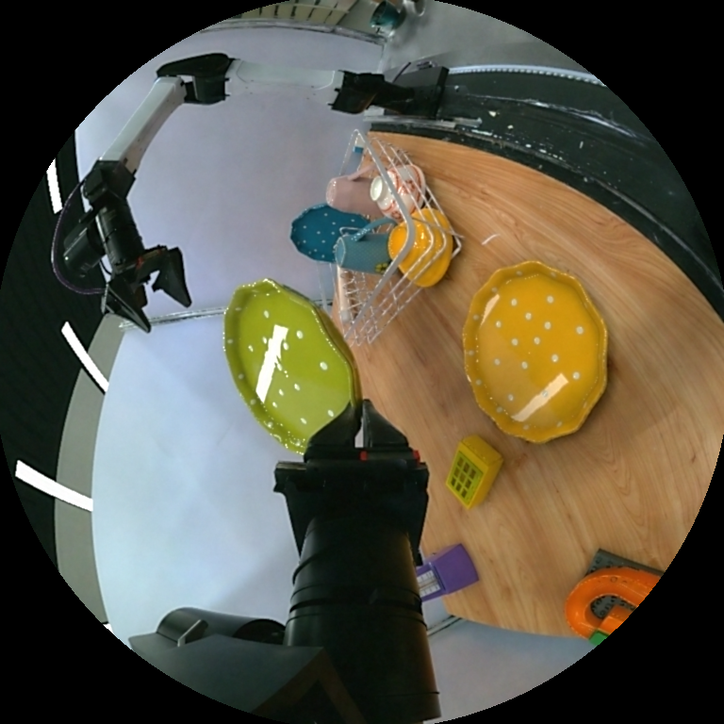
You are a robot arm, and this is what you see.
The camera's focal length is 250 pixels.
Going straight from the surface at (533,190) to the green plate seen at (320,370) covers 12.0 inches.
In this photo, of the yellow block seen at (486,462) and the green plate seen at (320,370), the more distant one is the yellow block.
In this image, the depth of the yellow plate seen at (534,392) is roughly 9.4 inches.
Of the white wire dish rack seen at (368,303) and the surface at (208,171), the one in front from the camera's view is the white wire dish rack seen at (368,303).
When the surface at (351,468) and the surface at (481,365) are compared by camera distance, the farther is the surface at (481,365).
In this image, the depth of the surface at (533,190) is roughly 7.6 inches.
Of the two, the surface at (636,366) and the surface at (470,96), the farther is the surface at (470,96).
In this image, the depth of the surface at (513,416) is roughly 10.6 inches.
